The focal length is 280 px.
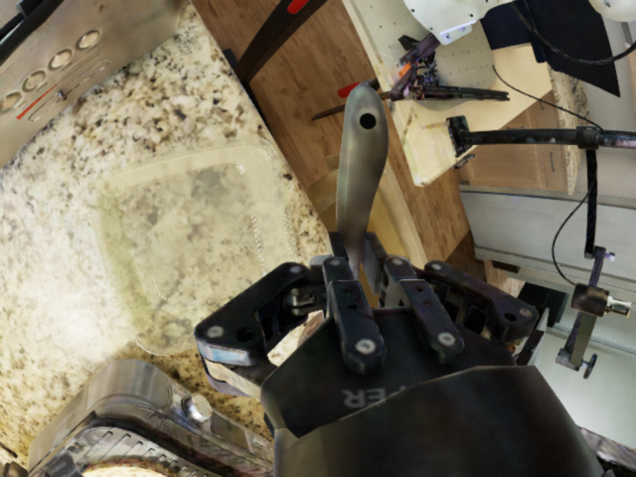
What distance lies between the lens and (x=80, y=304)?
207mm

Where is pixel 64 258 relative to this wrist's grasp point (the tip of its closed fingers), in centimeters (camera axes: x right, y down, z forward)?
(-26.5, 1.5, 2.1)

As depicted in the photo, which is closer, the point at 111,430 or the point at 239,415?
the point at 111,430

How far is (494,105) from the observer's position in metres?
0.593

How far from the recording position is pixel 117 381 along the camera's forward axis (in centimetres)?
19.2

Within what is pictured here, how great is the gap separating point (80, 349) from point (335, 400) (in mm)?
304

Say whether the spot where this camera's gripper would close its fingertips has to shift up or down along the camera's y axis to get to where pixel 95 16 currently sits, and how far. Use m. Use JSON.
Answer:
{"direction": "up", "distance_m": 0.143}

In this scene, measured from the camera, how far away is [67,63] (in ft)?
0.373

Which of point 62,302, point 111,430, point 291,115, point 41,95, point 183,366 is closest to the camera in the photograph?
point 41,95

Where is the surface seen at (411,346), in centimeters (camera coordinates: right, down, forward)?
(2.9, 3.4, 8.1)

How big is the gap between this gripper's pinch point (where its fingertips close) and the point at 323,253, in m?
0.170

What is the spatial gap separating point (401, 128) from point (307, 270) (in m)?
0.415

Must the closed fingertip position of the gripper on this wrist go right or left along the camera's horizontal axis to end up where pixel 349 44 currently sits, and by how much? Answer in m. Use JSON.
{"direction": "right", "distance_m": 0.155}

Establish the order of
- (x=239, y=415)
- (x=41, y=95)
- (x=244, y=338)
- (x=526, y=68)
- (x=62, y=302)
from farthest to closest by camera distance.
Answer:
(x=526, y=68) → (x=239, y=415) → (x=62, y=302) → (x=41, y=95) → (x=244, y=338)

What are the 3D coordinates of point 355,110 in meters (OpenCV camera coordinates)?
(0.019, -0.064, 0.131)

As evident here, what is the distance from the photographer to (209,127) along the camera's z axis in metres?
0.252

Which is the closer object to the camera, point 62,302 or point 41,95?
point 41,95

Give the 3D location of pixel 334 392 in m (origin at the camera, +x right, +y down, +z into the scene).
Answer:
(0.004, 0.040, 0.065)

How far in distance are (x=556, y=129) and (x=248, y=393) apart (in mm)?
549

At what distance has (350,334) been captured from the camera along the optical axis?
77 millimetres

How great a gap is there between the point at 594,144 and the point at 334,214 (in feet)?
1.652

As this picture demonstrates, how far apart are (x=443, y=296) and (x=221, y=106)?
0.260 m

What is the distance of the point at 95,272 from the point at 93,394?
0.391 ft

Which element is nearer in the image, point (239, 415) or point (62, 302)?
point (62, 302)

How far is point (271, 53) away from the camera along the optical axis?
762 mm

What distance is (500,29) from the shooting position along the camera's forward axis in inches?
19.66

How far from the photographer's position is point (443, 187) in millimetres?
1868
